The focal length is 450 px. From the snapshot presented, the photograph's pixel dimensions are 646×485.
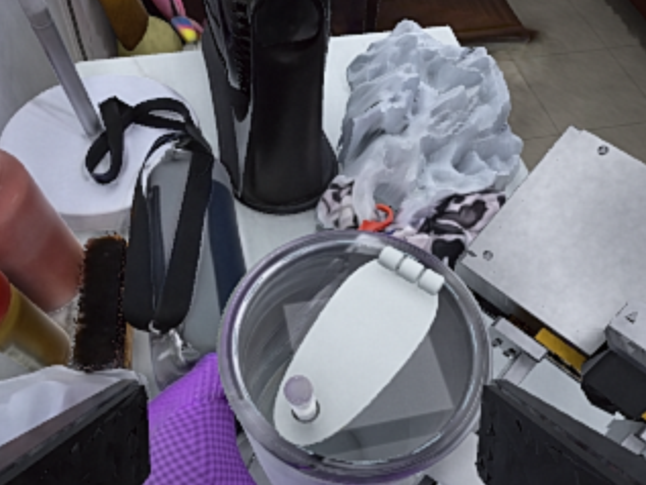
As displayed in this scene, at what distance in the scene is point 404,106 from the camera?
503 mm

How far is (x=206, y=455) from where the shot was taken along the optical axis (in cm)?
25.5

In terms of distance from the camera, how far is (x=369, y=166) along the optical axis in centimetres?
51.0

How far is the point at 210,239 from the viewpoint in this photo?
38.6 cm

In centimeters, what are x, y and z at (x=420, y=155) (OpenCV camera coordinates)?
(10.5, -8.4, 51.4)

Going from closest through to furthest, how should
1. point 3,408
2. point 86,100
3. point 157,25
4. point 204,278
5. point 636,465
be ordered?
point 636,465, point 3,408, point 204,278, point 86,100, point 157,25

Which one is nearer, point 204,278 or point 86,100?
point 204,278

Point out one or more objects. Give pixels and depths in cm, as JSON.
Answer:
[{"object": "tumbler", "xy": [400, 335], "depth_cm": 16.4}]

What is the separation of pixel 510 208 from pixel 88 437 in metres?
0.203

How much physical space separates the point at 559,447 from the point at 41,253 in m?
0.433

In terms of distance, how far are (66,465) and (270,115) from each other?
407mm

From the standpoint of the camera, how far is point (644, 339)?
186mm

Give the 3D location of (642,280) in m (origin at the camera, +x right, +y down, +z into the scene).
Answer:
(0.138, 0.019, 0.196)

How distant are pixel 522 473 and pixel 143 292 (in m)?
0.337

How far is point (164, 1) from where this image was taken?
1260 millimetres

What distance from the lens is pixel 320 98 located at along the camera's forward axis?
452 mm

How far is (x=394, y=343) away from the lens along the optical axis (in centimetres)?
16.1

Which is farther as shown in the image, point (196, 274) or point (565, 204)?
point (196, 274)
